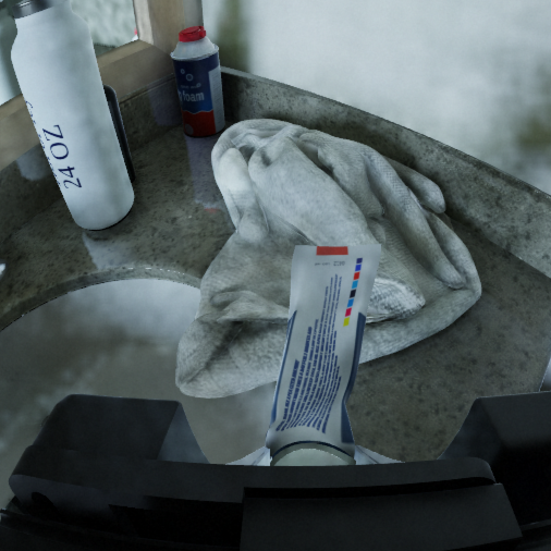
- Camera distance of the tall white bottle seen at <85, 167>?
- approx. 35.2cm
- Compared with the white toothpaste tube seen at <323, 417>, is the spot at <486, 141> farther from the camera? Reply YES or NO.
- YES
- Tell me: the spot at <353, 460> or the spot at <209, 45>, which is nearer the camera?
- the spot at <353, 460>
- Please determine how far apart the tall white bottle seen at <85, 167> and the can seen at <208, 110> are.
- approx. 21.6cm
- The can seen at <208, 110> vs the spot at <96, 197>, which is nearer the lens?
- the spot at <96, 197>
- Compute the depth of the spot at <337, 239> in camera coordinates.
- approx. 33.1cm
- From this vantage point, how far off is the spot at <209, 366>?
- approx. 32.0cm
